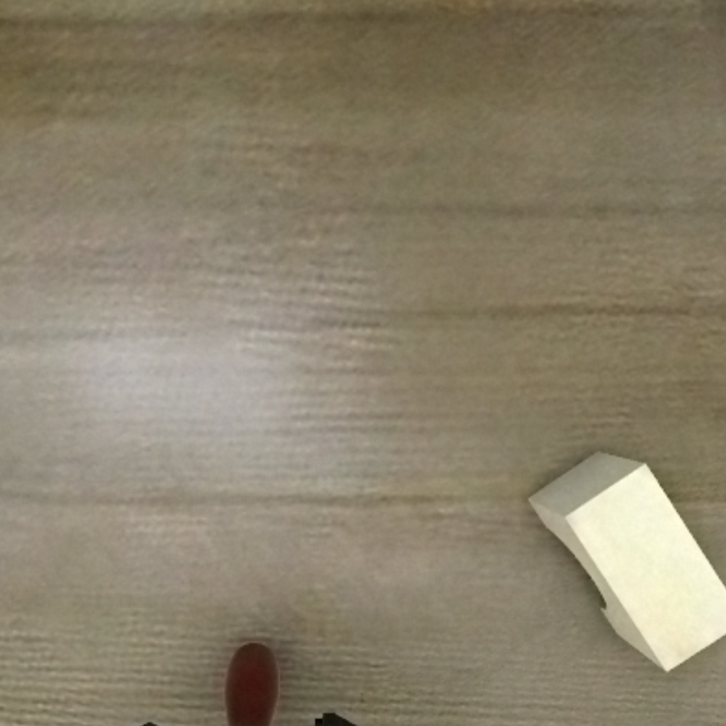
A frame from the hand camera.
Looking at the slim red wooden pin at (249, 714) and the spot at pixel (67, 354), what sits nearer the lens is the slim red wooden pin at (249, 714).
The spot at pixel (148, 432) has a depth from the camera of 21.1 centimeters.
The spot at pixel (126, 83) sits 21.4 centimeters from the camera.
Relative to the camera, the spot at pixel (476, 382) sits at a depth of 22.7 centimeters.
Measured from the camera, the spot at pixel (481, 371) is 22.7 centimeters away.
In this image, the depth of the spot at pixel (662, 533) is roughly 20.3 centimeters.
